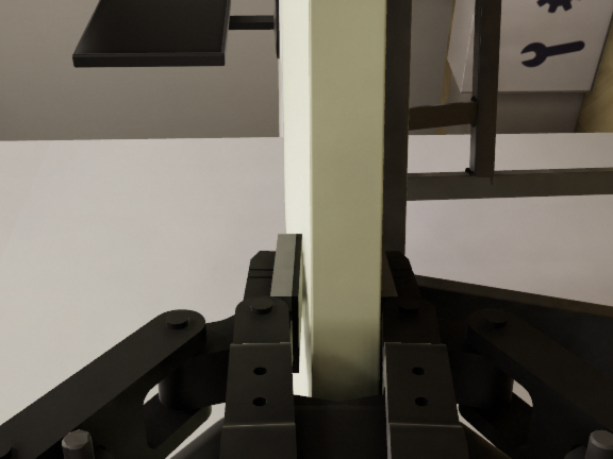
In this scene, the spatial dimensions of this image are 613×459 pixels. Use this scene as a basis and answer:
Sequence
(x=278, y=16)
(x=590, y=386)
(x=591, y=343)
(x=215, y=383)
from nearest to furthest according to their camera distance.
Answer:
(x=590, y=386) < (x=215, y=383) < (x=591, y=343) < (x=278, y=16)

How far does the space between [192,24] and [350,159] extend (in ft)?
6.020

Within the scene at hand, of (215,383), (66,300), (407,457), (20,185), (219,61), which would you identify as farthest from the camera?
(219,61)

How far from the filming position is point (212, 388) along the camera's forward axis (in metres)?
0.168

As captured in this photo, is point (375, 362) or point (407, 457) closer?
point (407, 457)

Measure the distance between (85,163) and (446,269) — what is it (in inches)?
27.63

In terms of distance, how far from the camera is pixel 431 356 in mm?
145

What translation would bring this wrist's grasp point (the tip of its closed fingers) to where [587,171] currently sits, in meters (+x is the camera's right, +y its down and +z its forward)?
(0.345, -0.085, 0.736)

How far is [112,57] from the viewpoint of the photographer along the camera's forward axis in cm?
174.8

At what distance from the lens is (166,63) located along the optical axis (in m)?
1.761

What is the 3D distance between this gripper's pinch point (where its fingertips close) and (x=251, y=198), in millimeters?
1139

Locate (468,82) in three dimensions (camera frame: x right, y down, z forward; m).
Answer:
(0.382, -0.347, 1.783)

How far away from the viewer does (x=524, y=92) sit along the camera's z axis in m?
1.843

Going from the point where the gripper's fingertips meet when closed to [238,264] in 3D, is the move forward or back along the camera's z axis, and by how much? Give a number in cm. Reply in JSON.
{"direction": "forward", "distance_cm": 98.9}

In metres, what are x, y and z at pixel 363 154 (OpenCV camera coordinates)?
(0.011, -0.015, 0.149)

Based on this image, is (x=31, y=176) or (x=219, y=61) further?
(x=219, y=61)

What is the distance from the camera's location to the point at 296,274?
0.187 m

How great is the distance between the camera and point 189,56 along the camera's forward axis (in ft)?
5.756

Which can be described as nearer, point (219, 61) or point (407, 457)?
point (407, 457)

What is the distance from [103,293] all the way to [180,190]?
0.931 feet

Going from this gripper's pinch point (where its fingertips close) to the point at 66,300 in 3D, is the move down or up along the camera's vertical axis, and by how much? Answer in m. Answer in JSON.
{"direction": "down", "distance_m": 0.092}

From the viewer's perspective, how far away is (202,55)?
69.09 inches

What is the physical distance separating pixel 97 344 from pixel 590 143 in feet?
3.331

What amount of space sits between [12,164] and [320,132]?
1.392m

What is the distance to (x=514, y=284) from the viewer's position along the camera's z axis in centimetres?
116.6

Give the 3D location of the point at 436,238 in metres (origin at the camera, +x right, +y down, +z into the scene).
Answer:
(0.216, 0.015, 1.254)

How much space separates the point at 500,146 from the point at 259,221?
0.527m
